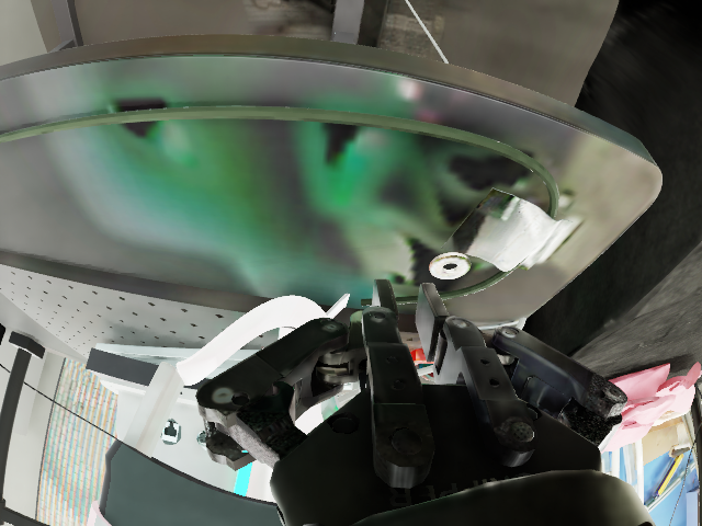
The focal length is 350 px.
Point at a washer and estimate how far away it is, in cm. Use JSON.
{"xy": [438, 263], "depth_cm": 16.7}
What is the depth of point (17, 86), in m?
0.081
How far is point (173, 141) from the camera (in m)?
0.114
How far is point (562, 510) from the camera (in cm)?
3.0
